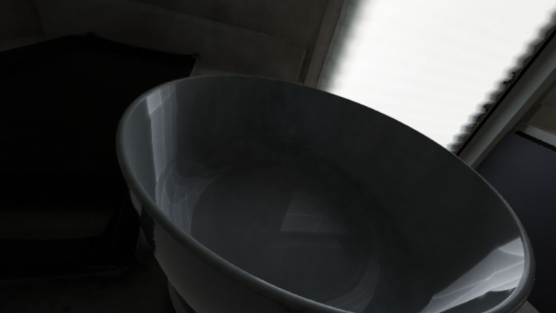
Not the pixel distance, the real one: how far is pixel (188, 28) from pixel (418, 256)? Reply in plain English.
Best guess: 0.642 m.

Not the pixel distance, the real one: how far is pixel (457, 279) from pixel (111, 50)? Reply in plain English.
Best guess: 0.587 m.

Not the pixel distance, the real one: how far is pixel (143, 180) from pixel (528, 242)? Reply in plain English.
Best guess: 0.149 m.

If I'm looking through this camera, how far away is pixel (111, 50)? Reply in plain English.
Somewhere near 0.434 m.

